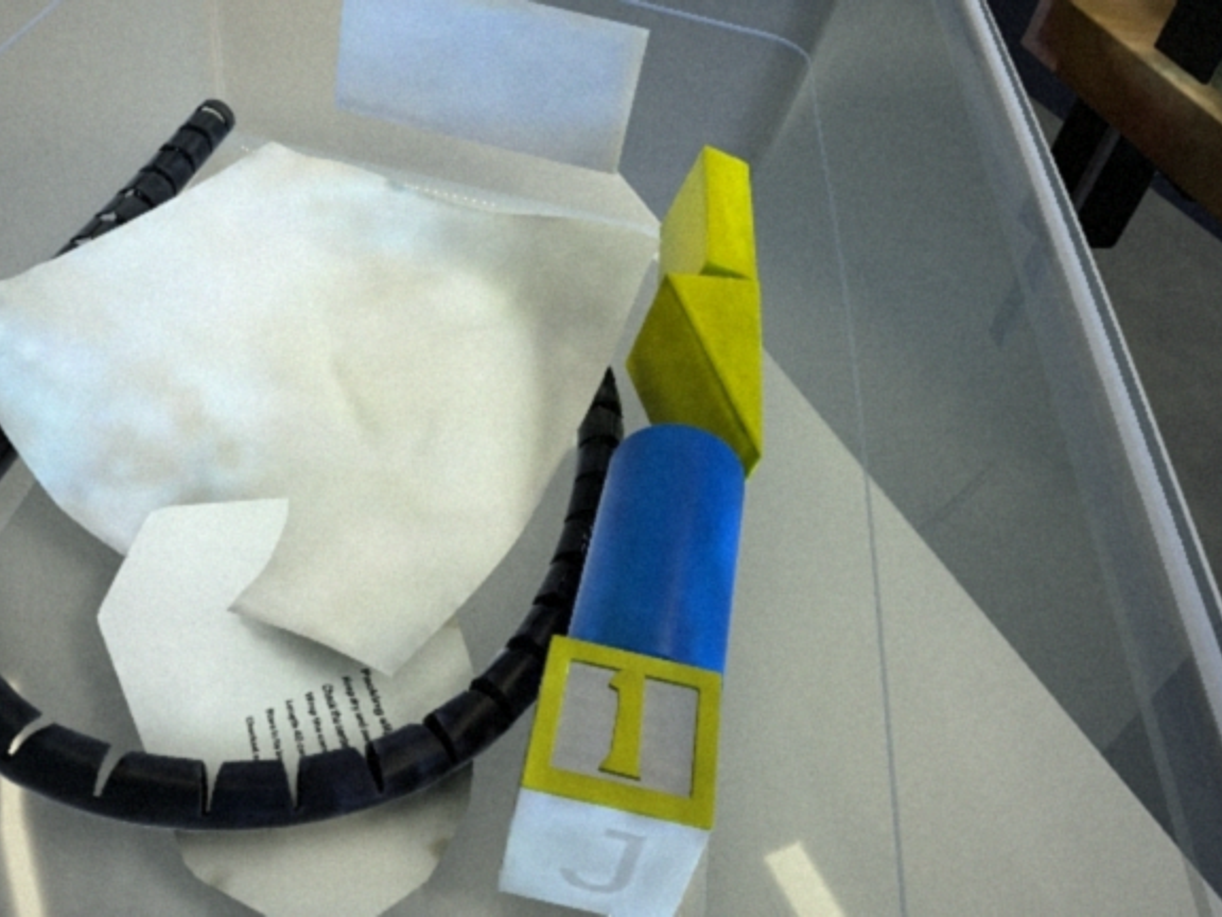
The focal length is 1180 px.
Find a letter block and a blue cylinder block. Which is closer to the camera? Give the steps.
Letter block: pixel (641, 784), depth ≈ 17.6 cm
Blue cylinder block: pixel (660, 525), depth ≈ 21.6 cm
Depths: 17.6 < 21.6
Answer: letter block
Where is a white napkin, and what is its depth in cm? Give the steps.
Pixel: (452, 325)
Opposite edges: (40, 264), (555, 469)
Apparent size = sqrt((555 - 40)^2 + (469 - 264)^2) = 554 px
Actual size ≈ 12.0 cm
Depth = focal length * actual size / apparent size = 1180 * 12.0 / 554 = 25.6 cm
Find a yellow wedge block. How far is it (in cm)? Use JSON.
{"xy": [679, 376], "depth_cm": 27.1}
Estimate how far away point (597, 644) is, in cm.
19.8
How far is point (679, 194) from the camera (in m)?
0.337
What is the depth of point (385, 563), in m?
0.225
